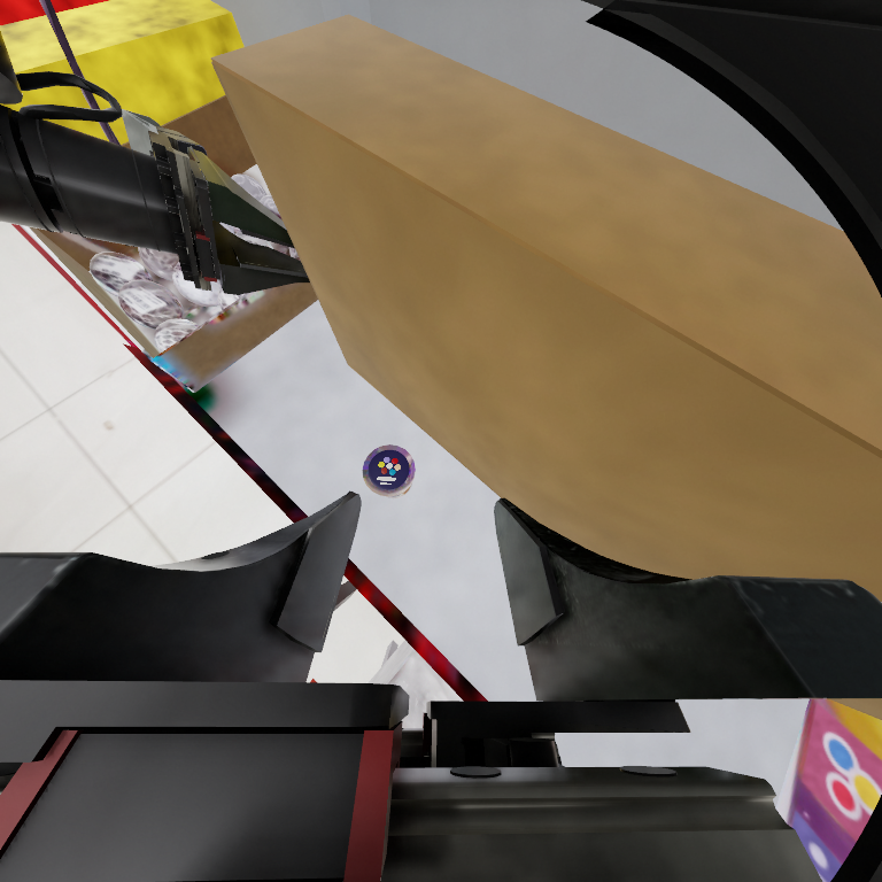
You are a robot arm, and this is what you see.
- How much reach is still needed along the approach axis to get level with point column 606, row 269? Tell me briefly.
- Roughly 1.1cm ahead of the tips.
- How far is point column 569, row 489 from where the picture was taken? Tell me briefly.
- 17.4cm.
- Along the approach direction, how far is point column 595, row 374 past the fingertips? Answer in a sentence.
- Point column 595, row 374 is 0.6cm ahead.
- For point column 595, row 374, what's the left/right correction for the gripper? Answer in a sentence.
- It's 6.4cm right.
